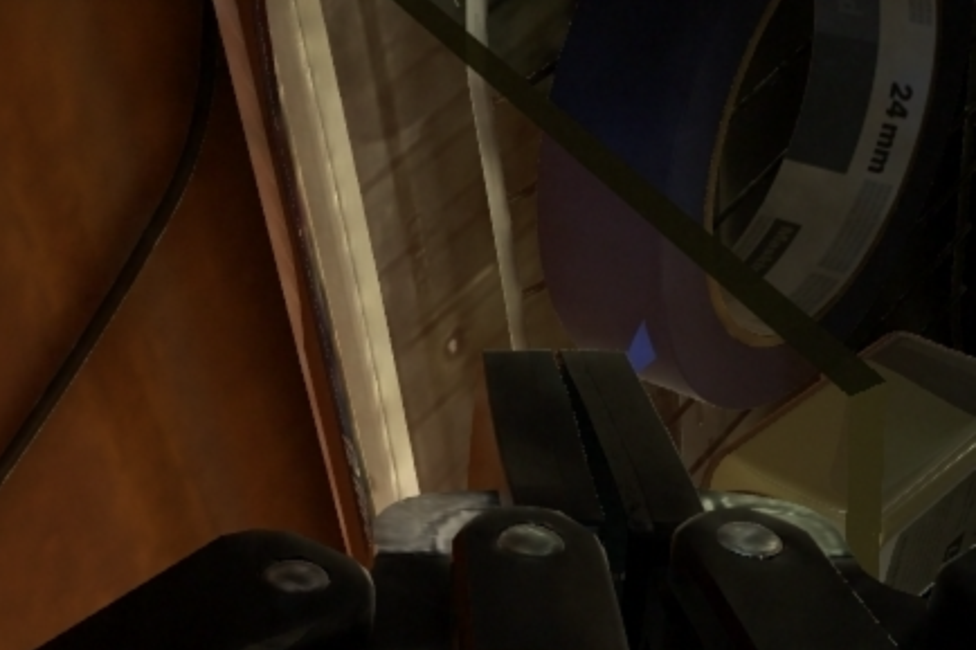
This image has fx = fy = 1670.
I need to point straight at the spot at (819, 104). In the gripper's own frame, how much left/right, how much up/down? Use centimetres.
right: 8.8; down: 1.7
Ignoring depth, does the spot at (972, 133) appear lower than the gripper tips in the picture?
no
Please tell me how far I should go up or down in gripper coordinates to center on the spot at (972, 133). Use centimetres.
down: 4.7
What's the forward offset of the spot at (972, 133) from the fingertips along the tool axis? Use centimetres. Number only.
26.9
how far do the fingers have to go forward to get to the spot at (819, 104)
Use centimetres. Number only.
18.7
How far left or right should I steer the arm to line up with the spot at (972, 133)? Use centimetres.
right: 15.7
